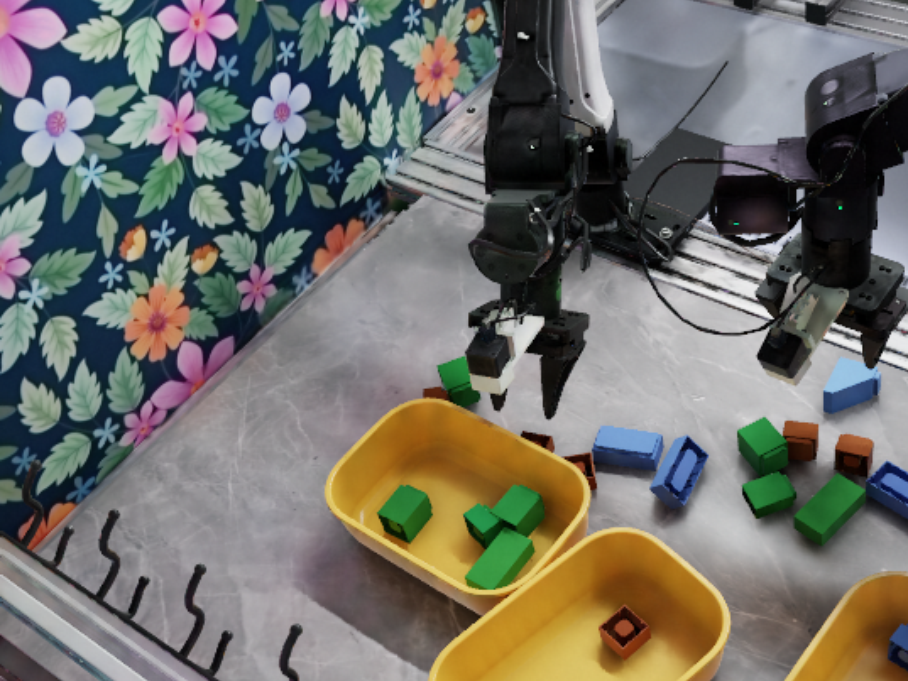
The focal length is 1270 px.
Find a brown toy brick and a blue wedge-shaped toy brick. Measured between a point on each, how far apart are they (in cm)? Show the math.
Brown toy brick: pixel (616, 629), depth ≈ 109.9 cm
Blue wedge-shaped toy brick: pixel (854, 384), depth ≈ 122.9 cm
Gap across the image ≈ 32.0 cm
Depth gap = 122.9 - 109.9 = 13.0 cm
Distance = √(gap across the image² + depth gap²) = √(32.0² + 13.0²) = 34.5 cm
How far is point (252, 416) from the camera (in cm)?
137.5
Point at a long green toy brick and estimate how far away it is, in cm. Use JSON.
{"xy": [497, 565], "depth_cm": 116.2}
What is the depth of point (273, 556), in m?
1.24
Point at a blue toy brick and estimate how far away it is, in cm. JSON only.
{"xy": [881, 487], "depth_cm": 116.7}
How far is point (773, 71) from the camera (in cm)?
165.2
